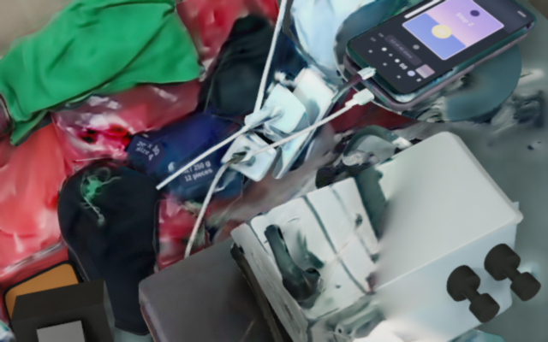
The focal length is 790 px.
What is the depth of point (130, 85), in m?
0.705
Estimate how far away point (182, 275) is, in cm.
61.5
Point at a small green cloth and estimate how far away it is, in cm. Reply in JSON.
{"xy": [30, 80], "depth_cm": 69.9}
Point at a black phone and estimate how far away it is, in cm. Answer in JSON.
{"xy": [424, 39], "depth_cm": 68.5}
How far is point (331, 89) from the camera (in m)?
0.743
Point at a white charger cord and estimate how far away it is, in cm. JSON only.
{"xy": [241, 156], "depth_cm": 70.3}
